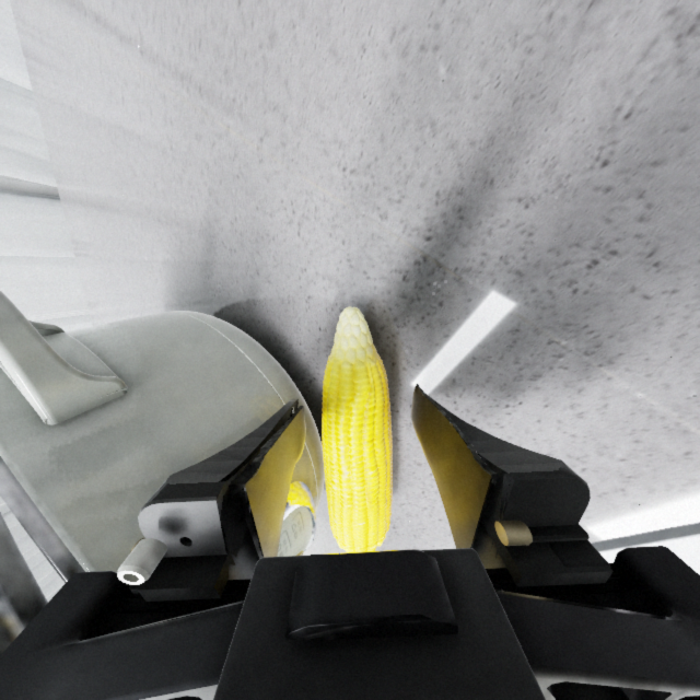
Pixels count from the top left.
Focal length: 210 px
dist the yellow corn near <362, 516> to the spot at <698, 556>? 30.6 centimetres
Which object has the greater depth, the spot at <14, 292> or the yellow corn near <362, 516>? The spot at <14, 292>
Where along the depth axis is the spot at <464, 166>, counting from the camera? 9.1 centimetres
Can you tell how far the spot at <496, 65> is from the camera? 7.8 centimetres
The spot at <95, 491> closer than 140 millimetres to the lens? Yes
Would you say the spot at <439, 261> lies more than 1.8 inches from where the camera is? Yes
